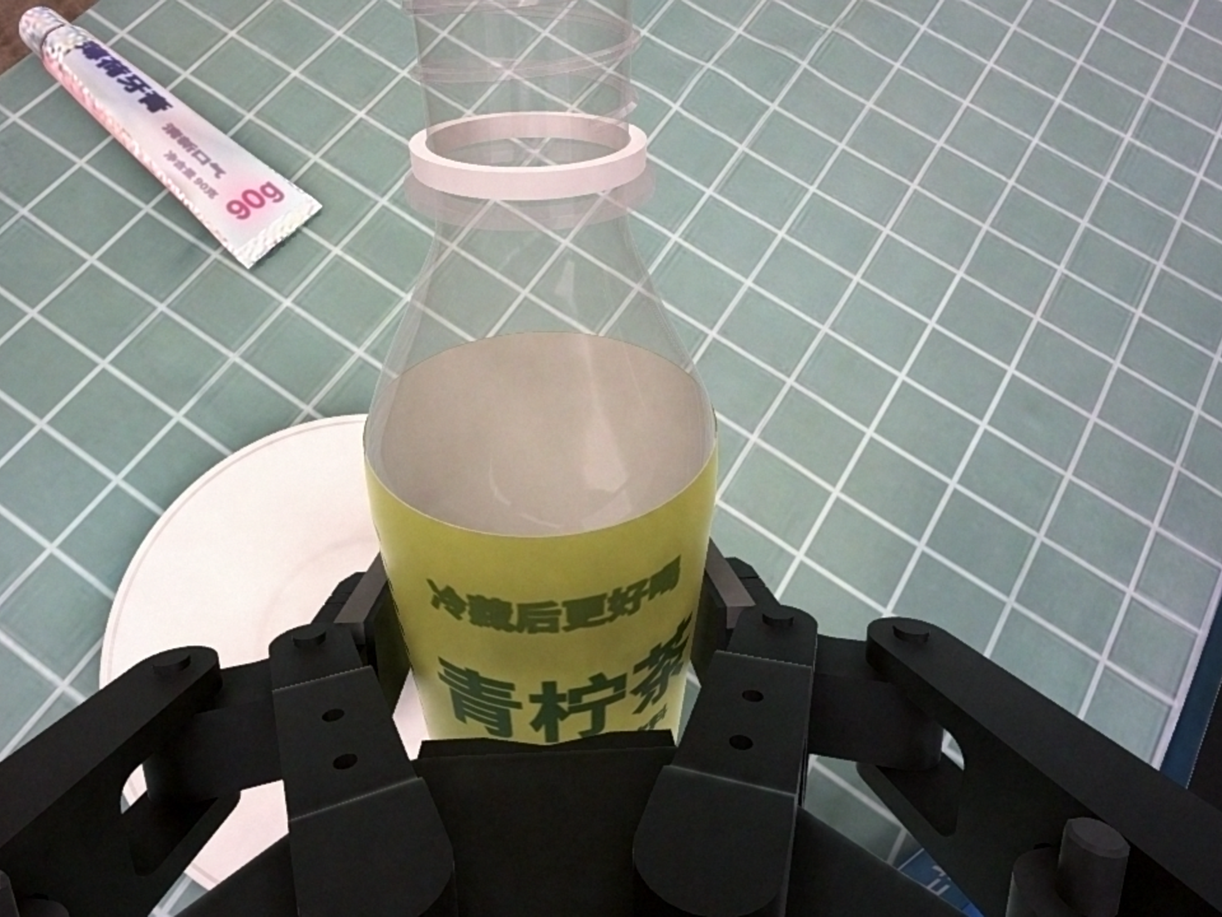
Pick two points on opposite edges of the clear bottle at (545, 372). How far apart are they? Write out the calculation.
Real size ≈ 4.7 cm
Edges: (380, 372), (698, 372)
Apparent size = 698 - 380 = 318 px
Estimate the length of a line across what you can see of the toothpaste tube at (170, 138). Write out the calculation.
Real size ≈ 16.1 cm
Edges: (48, 34), (285, 237)
Apparent size = √((285 - 48)² + (237 - 34)²) = 312 px
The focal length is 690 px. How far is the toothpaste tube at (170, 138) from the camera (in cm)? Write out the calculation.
Distance = focal length · real size / apparent size = 690 · 16.1 / 312 = 35.6 cm
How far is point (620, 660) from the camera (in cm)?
11.0
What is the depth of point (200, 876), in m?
0.26
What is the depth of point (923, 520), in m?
0.34
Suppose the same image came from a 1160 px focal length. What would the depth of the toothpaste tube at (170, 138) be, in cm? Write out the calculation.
Distance = focal length · real size / apparent size = 1160 · 16.1 / 312 = 59.9 cm
